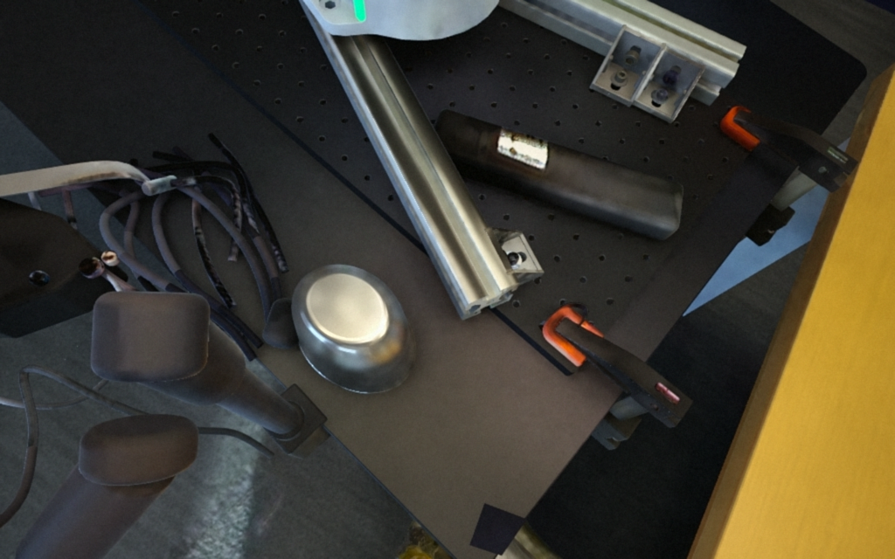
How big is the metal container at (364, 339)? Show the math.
Real size ≈ 9.8 cm
Edge pixels: (320, 267), (383, 393)
Size in pixels = √((383 − 320)² + (393 − 267)²) = 141 px
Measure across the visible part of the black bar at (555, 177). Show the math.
Real size ≈ 4.6 cm
Edge pixels: (547, 204), (566, 146)
Size in pixels = √((566 − 547)² + (204 − 146)²) = 61 px
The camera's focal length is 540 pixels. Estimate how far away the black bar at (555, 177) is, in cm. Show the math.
Distance = focal length × real size ÷ size in pixels = 540 × 4.6 ÷ 61 = 40.7 cm
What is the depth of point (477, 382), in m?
0.39
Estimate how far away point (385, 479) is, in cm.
35.8
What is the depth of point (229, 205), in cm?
41.2
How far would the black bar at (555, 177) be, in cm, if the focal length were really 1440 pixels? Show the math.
Distance = focal length × real size ÷ size in pixels = 1440 × 4.6 ÷ 61 = 108.6 cm
